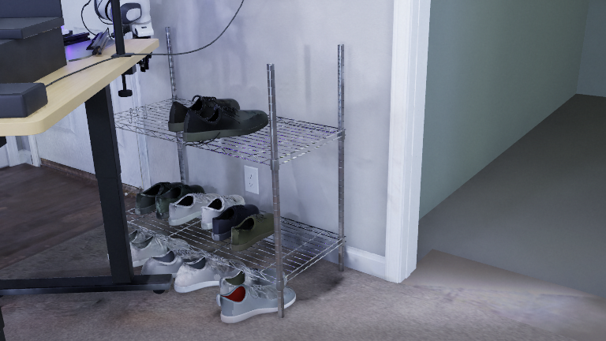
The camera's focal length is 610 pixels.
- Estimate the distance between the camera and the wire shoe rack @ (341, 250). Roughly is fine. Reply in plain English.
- Depth: 2.4 metres.
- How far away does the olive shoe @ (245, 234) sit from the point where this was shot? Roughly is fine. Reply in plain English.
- I'd say 2.3 metres.
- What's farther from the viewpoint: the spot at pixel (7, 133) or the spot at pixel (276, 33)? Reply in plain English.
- the spot at pixel (276, 33)
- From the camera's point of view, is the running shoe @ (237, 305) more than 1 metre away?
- yes
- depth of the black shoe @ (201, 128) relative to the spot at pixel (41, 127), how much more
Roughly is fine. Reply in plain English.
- My estimate is 1.0 metres.
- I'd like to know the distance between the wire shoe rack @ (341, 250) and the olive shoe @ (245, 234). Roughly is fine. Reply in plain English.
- Best guess: 0.4 metres.
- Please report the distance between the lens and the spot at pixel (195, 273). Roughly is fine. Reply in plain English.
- Maybe 2.3 metres.
